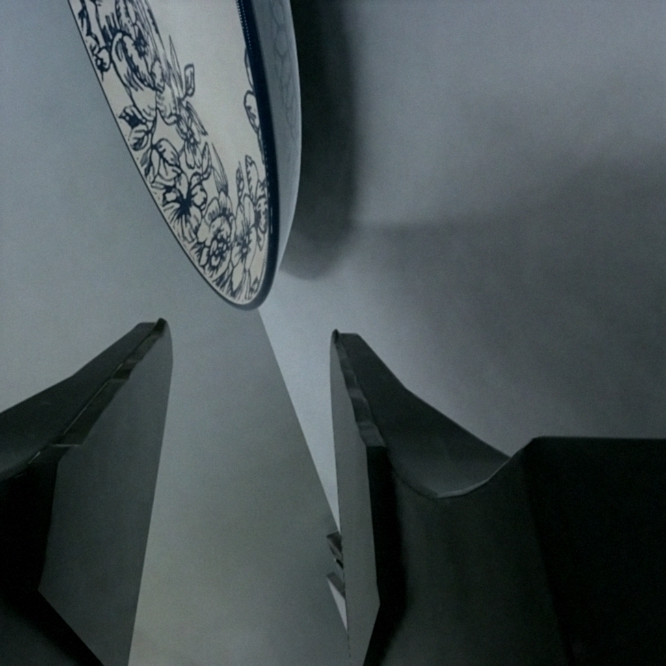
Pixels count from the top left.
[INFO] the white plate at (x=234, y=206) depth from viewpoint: 263 mm
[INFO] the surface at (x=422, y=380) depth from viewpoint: 207 mm
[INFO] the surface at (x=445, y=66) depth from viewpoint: 138 mm
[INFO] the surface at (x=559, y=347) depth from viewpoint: 140 mm
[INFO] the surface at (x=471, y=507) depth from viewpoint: 50 mm
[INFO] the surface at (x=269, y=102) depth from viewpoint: 150 mm
